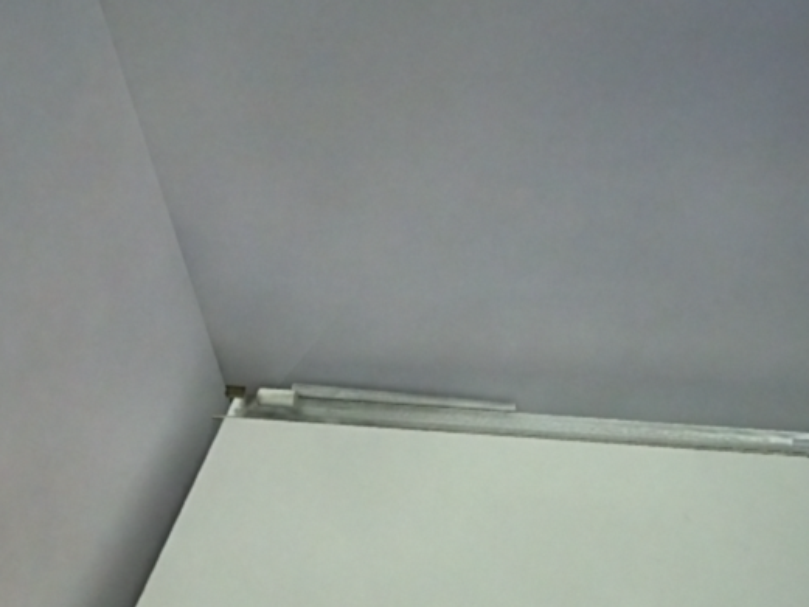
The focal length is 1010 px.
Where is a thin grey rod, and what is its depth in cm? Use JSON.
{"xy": [270, 398], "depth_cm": 72.5}
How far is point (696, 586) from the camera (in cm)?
54.9
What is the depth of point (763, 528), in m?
0.568
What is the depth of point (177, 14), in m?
0.557
